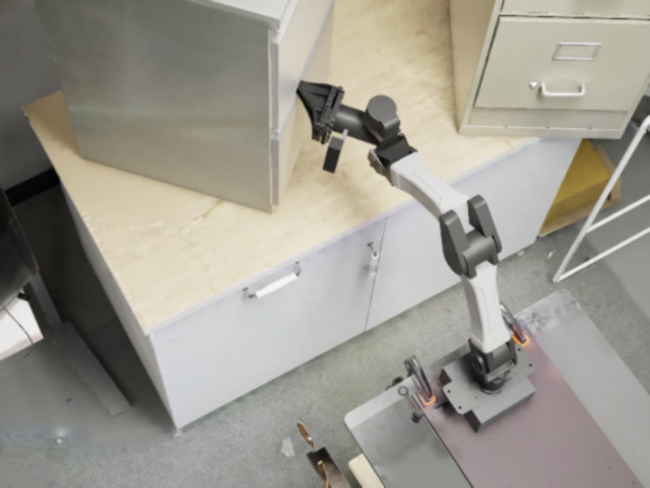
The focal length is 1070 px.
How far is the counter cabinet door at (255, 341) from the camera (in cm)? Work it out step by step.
Physical span ≈ 60.1 cm
Endpoints: (163, 386), (372, 286)
Span in the image = √((372 - 163)² + (386 - 286)²) = 232 px
Depth = focal length · physical span / span in the image = 1070 · 60.1 / 232 = 277.2 cm
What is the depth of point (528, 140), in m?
2.48
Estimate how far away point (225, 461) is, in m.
3.01
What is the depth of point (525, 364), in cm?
222.7
